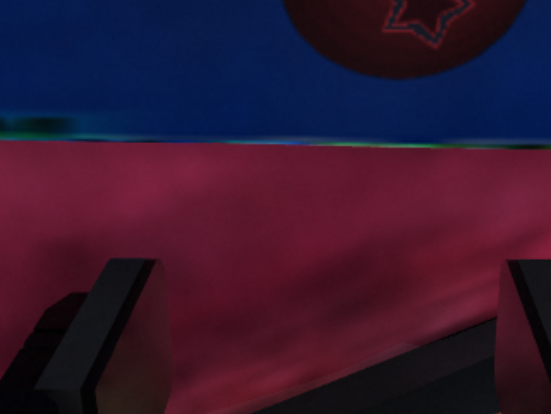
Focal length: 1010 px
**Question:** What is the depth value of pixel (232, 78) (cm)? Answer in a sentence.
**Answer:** It's 11.5 centimeters away.

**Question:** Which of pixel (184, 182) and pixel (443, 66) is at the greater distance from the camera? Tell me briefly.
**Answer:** Pixel (184, 182), by depth.

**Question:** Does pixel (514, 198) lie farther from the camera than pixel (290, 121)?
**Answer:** yes

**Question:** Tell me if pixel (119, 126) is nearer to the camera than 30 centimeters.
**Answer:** yes

